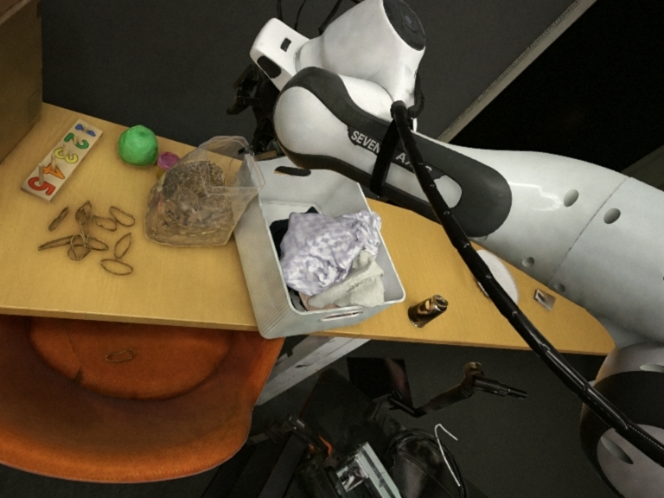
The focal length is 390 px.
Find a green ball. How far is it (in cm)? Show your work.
Position in the image: (131, 150)
Endpoints: (138, 125), (138, 166)
Apparent size = 166 - 125 = 41 px
Physical size ≈ 8.4 cm
Depth = focal length * physical size / apparent size = 390 * 8.4 / 41 = 79.9 cm
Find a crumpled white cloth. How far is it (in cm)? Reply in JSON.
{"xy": [371, 290], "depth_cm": 76.5}
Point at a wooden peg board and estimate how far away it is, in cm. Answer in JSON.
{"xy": [65, 159], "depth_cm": 75.6}
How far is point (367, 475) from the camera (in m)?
0.706
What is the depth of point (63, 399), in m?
0.725
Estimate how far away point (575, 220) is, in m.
0.296
